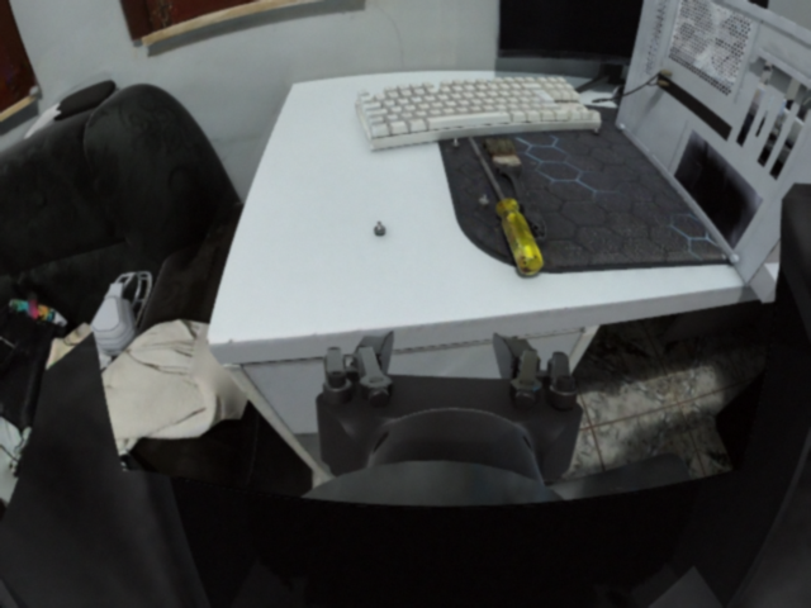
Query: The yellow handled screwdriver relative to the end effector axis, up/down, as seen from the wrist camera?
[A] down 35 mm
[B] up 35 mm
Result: B
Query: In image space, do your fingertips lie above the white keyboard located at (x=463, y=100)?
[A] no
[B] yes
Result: A
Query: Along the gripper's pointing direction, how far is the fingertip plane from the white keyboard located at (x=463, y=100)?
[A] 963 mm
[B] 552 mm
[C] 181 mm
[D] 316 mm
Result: D
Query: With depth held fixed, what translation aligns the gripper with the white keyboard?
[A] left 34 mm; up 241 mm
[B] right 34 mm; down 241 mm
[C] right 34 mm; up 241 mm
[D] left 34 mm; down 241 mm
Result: C
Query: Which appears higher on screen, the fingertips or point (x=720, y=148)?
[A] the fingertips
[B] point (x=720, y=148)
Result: B
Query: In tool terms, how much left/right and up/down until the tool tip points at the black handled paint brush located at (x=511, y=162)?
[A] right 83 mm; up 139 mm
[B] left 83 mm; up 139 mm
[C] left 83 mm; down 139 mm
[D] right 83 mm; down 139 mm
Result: A
